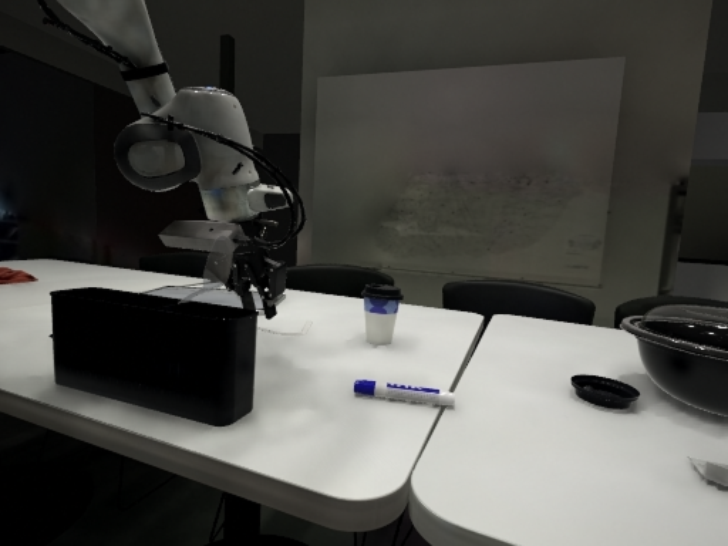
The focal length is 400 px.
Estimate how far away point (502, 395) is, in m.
0.543
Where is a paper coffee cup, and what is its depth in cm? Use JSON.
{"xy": [384, 327], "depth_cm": 74.2}
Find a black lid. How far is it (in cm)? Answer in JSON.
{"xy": [606, 390], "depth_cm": 58.1}
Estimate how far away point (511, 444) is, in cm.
41.6
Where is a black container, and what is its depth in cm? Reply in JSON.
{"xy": [164, 373], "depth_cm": 42.0}
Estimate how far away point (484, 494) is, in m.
0.332
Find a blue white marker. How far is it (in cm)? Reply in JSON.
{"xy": [387, 390], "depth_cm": 50.0}
